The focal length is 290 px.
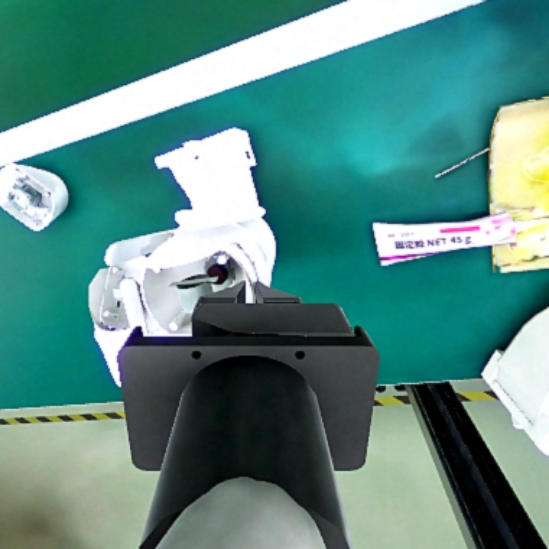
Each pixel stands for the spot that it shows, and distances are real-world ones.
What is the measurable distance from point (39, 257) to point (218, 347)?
1.473ft

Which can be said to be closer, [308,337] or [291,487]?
[291,487]

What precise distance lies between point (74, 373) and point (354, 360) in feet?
1.763

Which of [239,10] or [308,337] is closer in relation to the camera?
[308,337]

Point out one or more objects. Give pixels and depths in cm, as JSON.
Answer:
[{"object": "white cap", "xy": [49, 192], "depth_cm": 32.2}]

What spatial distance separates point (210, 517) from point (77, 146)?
418 mm

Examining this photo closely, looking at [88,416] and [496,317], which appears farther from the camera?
[88,416]

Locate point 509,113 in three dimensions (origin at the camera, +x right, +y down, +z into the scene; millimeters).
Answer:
(211, -153, 250)

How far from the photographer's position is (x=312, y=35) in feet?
0.810

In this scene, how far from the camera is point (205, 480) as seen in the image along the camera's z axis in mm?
83

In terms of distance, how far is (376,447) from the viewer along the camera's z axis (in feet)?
5.048

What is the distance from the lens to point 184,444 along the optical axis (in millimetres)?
96

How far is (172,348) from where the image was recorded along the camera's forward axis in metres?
0.115

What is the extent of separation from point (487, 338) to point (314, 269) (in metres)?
0.212

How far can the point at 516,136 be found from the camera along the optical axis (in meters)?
0.265

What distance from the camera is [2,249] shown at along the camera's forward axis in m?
0.409

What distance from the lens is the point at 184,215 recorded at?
0.522 ft

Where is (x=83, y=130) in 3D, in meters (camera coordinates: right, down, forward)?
(-0.248, -0.190, 0.313)
